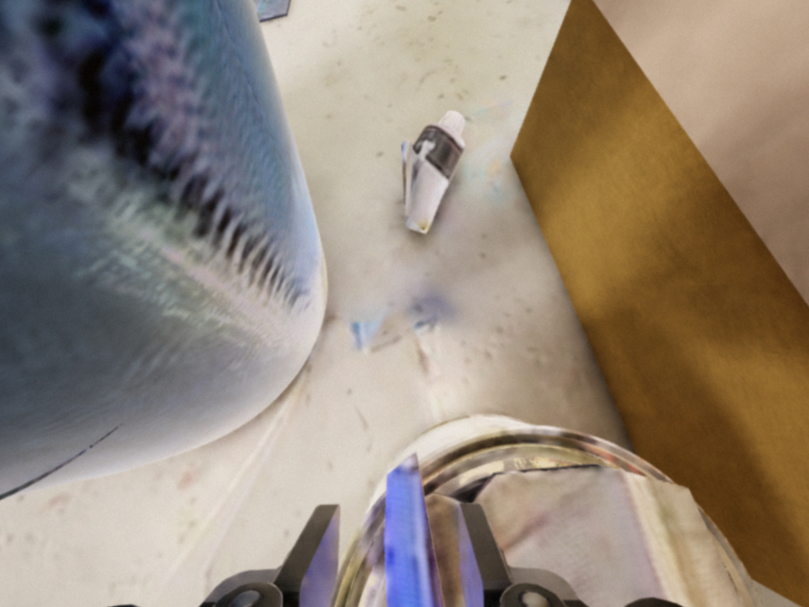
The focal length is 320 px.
Prompt: Teleop check — nudging the hand 0.067 metres forward, would it still be short of the small white container at pixel (424, 163)?
Response: yes

Prompt: Please identify which of the blue tapered block and point (396, 198) is closest to the gripper fingertips.
Response: the blue tapered block

Prompt: how far do the fingers have to go forward to get to point (200, 588)
[m] No need to be exact.
Response: 0.10 metres

Prompt: Which way must you shift to be aligned with the small white container at pixel (424, 163): left or right?
Response: right

Prompt: Sideways move to line up with point (200, 588), please. [m] No need to be exact.
Response: left by 0.12 metres

